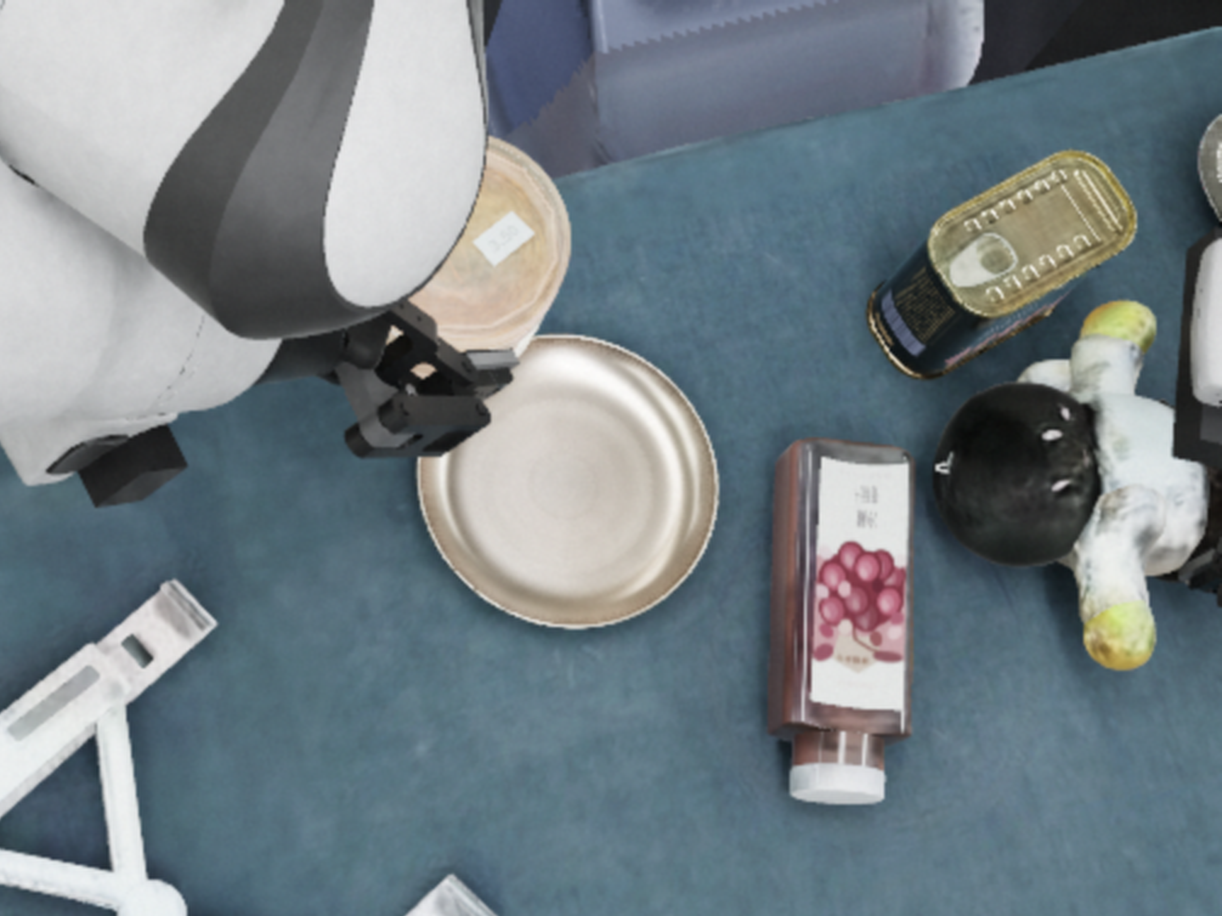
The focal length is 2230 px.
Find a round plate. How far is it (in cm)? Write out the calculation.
Pixel: (596, 521)
Edges: (480, 594), (676, 386)
Size in the image = √((676 - 480)² + (594 - 386)²) = 286 px
Actual size ≈ 13.7 cm
Distance = focal length × actual size / size in the image = 2230 × 13.7 / 286 = 106.8 cm
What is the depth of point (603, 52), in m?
1.277
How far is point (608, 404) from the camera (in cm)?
104.0
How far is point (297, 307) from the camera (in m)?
0.567
